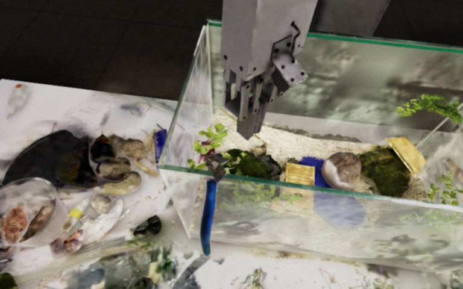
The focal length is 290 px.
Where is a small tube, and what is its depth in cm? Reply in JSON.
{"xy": [66, 227], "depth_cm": 49.8}
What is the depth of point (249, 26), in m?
0.241
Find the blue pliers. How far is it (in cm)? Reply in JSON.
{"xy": [207, 214], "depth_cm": 28.9}
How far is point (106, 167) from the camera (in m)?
0.537
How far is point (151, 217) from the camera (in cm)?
51.7
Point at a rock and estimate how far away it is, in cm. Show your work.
Location: (343, 176)
Endpoints: (322, 168), (359, 172)
Size in pixels = sqrt((359 - 322)^2 + (172 - 168)^2) = 37 px
Physical size: about 6.8 cm
Distance = focal length * physical size / size in pixels = 290 * 6.8 / 37 = 53.3 cm
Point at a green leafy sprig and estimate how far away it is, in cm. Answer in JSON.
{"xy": [450, 111], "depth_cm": 46.6}
